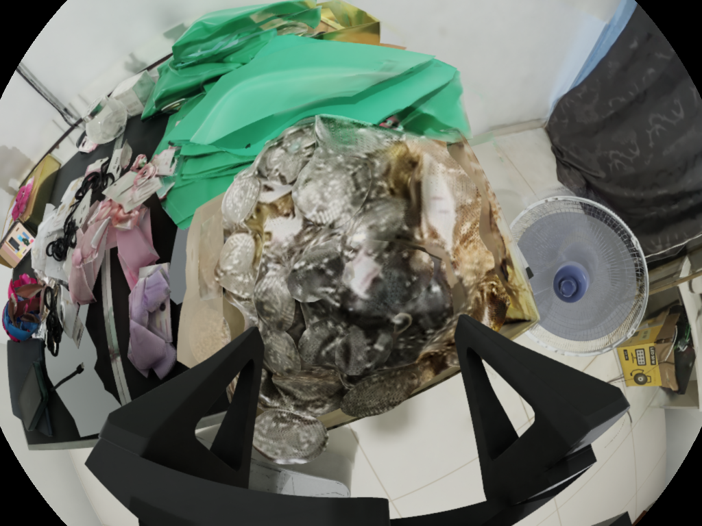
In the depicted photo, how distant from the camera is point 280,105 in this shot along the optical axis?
150 mm

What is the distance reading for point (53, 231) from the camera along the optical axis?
222 millimetres

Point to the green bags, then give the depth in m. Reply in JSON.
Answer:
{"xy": [258, 84], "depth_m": 0.202}

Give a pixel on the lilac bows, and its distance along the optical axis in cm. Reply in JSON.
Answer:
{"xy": [151, 294], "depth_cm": 20.4}

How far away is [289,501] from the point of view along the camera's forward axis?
0.03 m

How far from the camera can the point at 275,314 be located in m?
0.13

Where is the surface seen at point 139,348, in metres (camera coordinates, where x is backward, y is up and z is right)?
(-0.188, -0.081, -0.200)

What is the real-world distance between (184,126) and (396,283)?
0.32 metres

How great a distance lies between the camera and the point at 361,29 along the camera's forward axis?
1.013 feet

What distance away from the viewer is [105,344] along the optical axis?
21.0cm

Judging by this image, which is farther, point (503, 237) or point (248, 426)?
point (503, 237)

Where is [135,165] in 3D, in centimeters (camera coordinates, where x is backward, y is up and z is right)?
(-27.2, 13.8, -30.4)

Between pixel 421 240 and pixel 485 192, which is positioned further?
pixel 485 192

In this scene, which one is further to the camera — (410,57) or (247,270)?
(410,57)

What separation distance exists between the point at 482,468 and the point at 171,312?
0.905 feet

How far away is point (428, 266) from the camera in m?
0.12

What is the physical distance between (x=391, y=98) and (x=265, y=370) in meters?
0.20

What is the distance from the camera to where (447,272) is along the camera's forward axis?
0.13 metres

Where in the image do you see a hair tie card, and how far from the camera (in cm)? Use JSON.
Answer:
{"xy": [115, 166], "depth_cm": 26.3}

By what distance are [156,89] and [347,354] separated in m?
0.49
